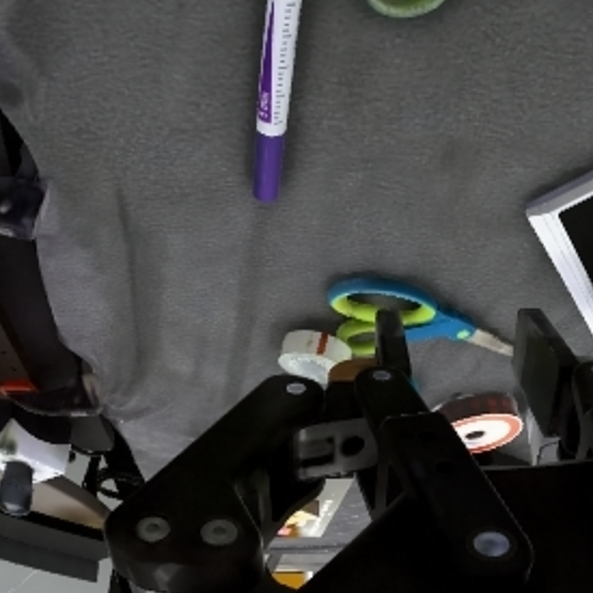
The picture puts the purple marker seen at (279, 29) at a depth of 23 centimetres.
The spot at (492, 591) is at a depth of 7 centimetres.
In camera coordinates, the spot at (89, 20) has a depth of 24 centimetres.
Seen from the camera, the spot at (307, 311) lies at a depth of 42 centimetres.
